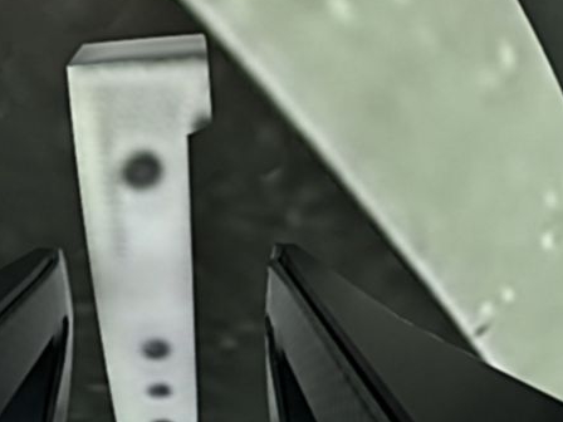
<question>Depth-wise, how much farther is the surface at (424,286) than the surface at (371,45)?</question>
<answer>about 25 mm</answer>
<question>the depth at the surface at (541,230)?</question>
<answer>about 95 mm</answer>
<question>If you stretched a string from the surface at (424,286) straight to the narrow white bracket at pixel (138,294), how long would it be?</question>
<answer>about 51 mm</answer>
